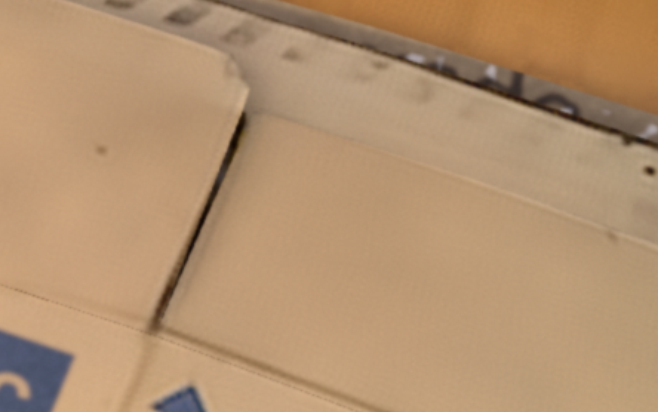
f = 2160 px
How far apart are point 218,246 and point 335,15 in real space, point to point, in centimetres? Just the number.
11.8

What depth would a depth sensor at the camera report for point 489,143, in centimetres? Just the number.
70.8

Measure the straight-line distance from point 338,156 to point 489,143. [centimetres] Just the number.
5.0

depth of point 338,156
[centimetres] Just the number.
70.0

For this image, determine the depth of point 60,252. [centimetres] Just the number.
66.3

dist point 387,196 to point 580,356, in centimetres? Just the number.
8.0

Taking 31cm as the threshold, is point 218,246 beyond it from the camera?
yes

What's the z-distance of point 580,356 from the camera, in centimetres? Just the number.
67.2

